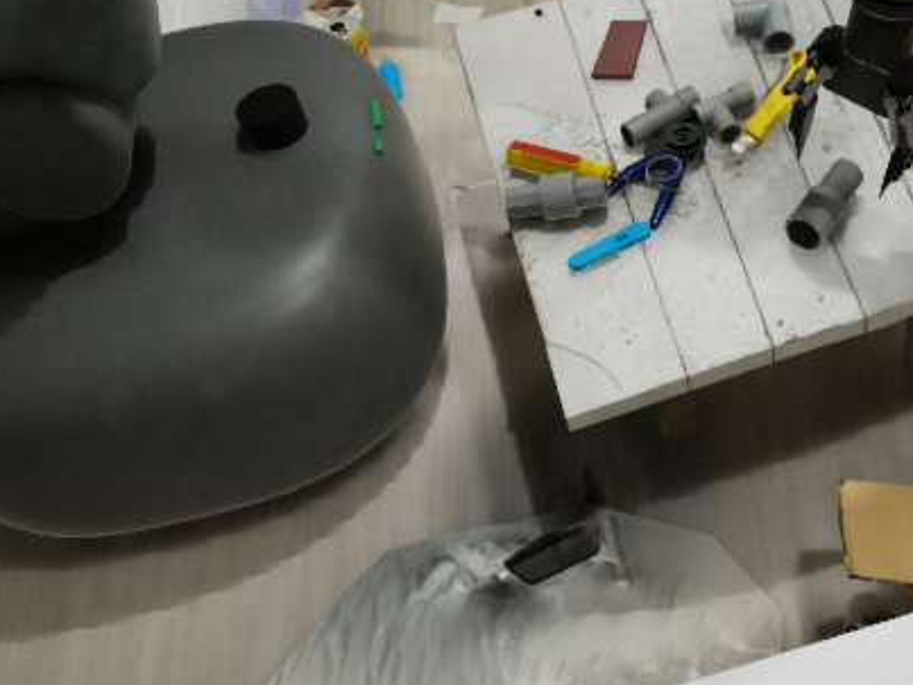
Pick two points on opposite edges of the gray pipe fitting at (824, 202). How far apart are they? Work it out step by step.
Real size ≈ 8.2 cm
Endpoints: (795, 244), (853, 163)
Size in pixels = sqrt((853 - 795)^2 + (244 - 163)^2) = 100 px
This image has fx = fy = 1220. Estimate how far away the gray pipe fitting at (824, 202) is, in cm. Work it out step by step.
Depth = focal length * real size / size in pixels = 1220 * 8.2 / 100 = 100.0 cm
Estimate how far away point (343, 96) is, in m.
1.18
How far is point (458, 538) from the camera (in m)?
1.16
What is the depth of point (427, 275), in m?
1.18
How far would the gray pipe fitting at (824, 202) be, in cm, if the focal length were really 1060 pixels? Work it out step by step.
Depth = focal length * real size / size in pixels = 1060 * 8.2 / 100 = 86.9 cm
